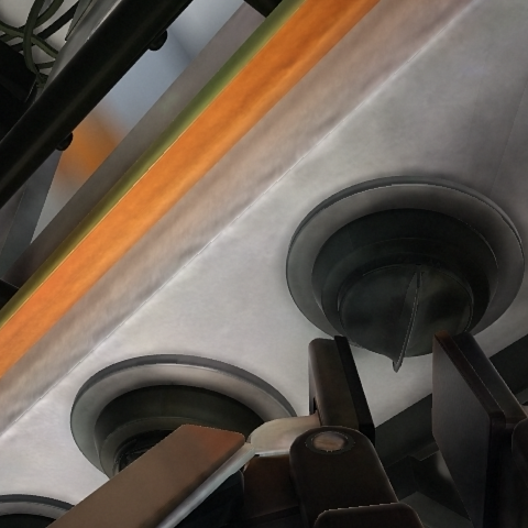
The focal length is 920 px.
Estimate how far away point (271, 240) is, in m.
0.19
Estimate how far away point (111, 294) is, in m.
0.22
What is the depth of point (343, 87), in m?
0.17
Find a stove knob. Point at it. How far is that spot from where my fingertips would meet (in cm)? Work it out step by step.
Where the fingertips would meet: at (388, 376), depth ≈ 17.3 cm
Stove knob: at (433, 256), depth ≈ 17.9 cm
Ahead = object depth − fingertip depth = 17.9 − 17.3 = 0.6 cm
Right of the fingertips ≈ 1.0 cm
Down from the fingertips ≈ -2.3 cm
Distance = √(ahead² + right² + down²) = √(0.6² + 1.0² + (-2.3)²) = 2.6 cm
